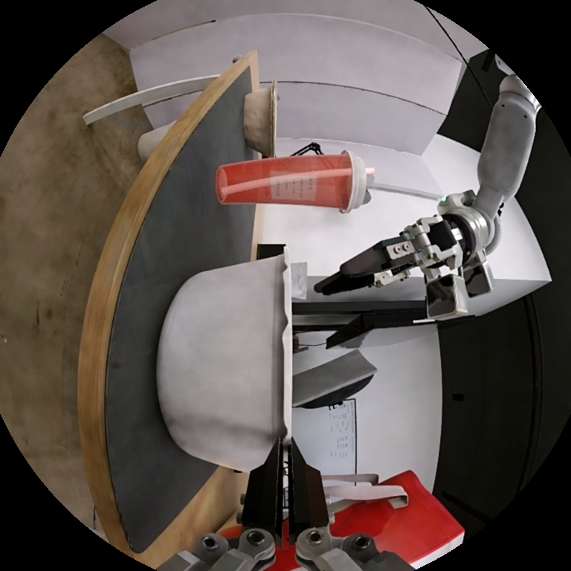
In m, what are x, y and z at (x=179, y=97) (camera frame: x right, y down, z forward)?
(-0.578, -1.024, 0.755)

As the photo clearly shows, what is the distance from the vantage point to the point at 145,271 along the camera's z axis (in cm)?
11.9

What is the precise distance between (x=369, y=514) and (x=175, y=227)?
0.359 metres

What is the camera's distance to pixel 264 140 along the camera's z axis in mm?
388

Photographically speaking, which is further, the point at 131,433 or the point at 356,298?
the point at 356,298

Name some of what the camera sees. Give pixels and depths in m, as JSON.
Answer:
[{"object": "beige disposable bowl", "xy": [257, 131], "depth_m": 0.374}, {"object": "red drink cup", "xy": [241, 184], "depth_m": 0.245}, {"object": "white round plastic bowl", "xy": [242, 355], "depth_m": 0.112}, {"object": "cup lid", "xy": [357, 175], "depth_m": 0.226}]

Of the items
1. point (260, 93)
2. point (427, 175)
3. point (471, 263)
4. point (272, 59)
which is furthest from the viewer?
point (427, 175)

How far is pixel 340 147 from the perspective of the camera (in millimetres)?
1108

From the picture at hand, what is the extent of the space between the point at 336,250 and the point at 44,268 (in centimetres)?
115.6

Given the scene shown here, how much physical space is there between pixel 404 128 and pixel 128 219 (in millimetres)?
1510

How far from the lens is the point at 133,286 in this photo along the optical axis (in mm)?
106

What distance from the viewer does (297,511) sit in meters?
0.043

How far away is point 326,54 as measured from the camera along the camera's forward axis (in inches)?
23.43

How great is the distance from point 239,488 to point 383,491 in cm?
29.9

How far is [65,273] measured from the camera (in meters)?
0.511

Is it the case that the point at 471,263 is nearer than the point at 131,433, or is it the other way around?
the point at 131,433

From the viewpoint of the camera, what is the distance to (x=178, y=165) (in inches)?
5.82

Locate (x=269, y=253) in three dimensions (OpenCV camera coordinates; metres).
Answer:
(-0.052, -0.102, 0.692)
